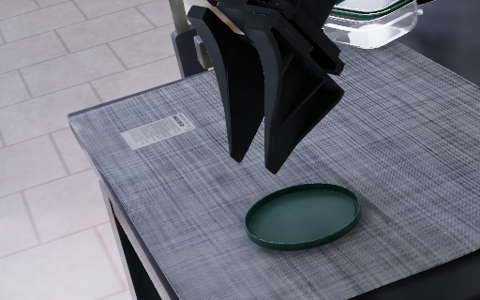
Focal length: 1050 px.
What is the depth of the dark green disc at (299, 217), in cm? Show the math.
True size ≈ 8.8 cm
Opposite edges: (244, 228), (360, 205)
Apparent size = √((360 - 244)² + (228 - 205)²) = 118 px
Distance = focal length · true size / apparent size = 1050 · 8.8 / 118 = 78.3 cm
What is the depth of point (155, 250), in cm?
77.8
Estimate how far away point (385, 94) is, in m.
0.95
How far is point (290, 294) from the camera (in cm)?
69.5
